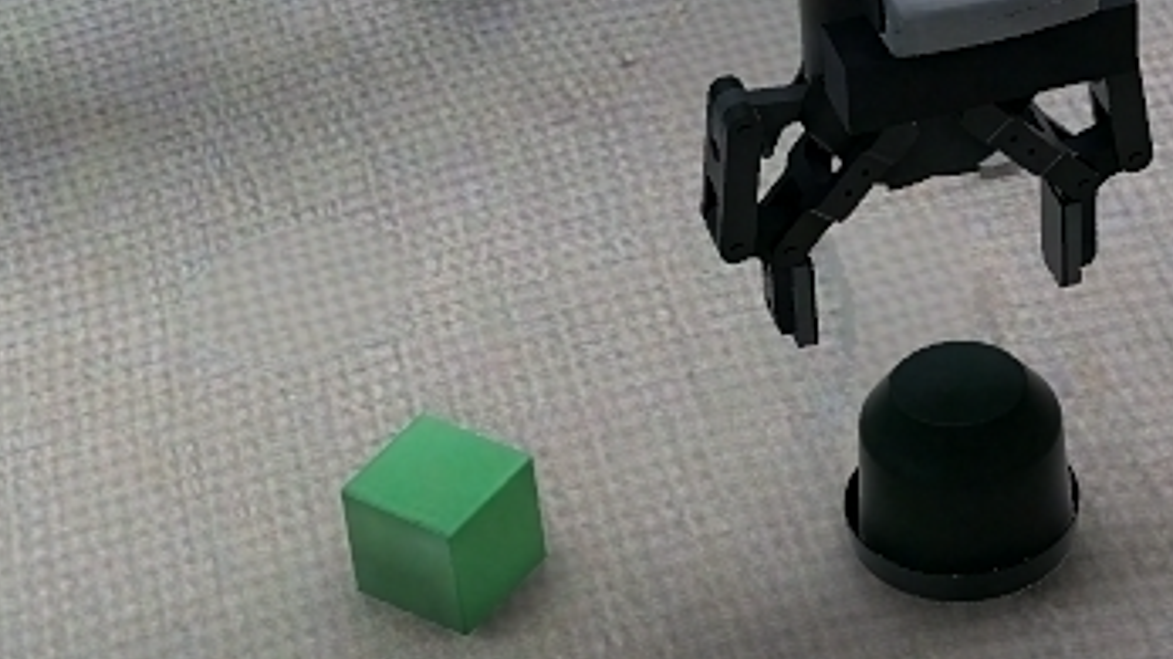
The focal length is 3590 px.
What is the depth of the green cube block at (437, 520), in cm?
136.1
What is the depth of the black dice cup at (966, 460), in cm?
126.3
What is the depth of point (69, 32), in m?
1.663
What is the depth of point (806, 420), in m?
1.361
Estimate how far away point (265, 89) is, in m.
1.598
